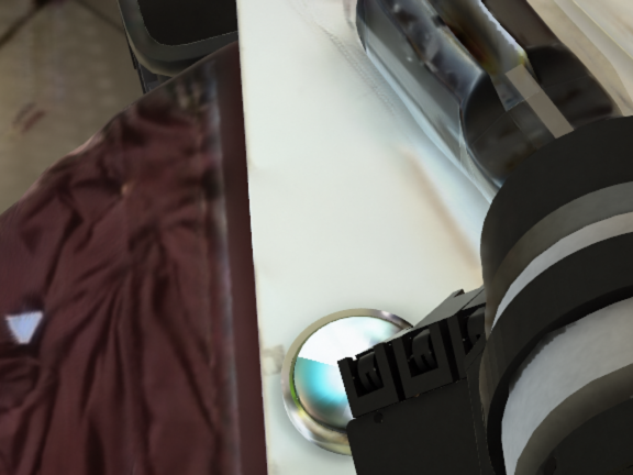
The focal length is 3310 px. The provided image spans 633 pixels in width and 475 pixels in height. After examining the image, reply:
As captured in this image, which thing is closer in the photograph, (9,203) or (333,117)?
(333,117)

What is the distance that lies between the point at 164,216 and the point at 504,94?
501 millimetres

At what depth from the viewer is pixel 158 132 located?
2.468m

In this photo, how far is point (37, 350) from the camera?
2.396 meters

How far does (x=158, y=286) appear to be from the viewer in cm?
239.9

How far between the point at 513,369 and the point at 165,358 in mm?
1206

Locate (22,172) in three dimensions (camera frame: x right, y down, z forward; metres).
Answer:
(-0.262, -0.058, 2.958)

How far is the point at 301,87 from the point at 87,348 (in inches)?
17.30

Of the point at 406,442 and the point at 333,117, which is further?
the point at 333,117

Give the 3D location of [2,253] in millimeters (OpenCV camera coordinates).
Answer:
(-234, 12, 2470)

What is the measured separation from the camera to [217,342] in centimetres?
236.9

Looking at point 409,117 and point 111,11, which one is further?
point 111,11

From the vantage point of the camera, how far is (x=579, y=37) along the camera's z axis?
2019mm

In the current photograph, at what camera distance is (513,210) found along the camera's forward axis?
1.243 metres

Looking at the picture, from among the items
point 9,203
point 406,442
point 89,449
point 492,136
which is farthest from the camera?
point 9,203

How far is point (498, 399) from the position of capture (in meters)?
1.189

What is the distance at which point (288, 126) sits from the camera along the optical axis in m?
2.000

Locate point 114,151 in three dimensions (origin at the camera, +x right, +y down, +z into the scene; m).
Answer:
(-0.150, -0.064, 2.470)

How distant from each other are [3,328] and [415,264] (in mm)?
560

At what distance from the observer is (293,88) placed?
2014 millimetres

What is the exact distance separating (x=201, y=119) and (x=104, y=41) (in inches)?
22.62

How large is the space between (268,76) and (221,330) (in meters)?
0.392

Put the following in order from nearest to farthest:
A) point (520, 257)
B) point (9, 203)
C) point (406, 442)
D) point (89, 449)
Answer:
point (520, 257) → point (406, 442) → point (89, 449) → point (9, 203)
